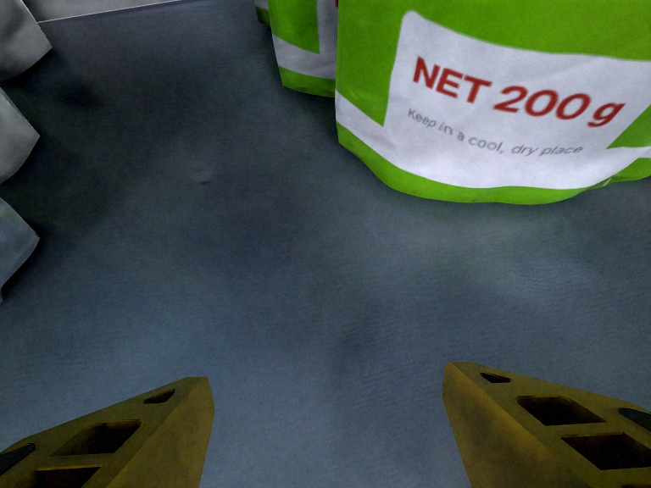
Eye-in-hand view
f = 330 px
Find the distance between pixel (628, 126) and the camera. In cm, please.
13.4 centimetres
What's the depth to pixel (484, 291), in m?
0.163 metres
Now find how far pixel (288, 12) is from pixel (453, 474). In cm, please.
23.1 centimetres
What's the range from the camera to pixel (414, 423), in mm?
138 millimetres
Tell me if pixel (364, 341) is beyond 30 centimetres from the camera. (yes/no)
no
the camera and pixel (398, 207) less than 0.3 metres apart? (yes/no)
yes
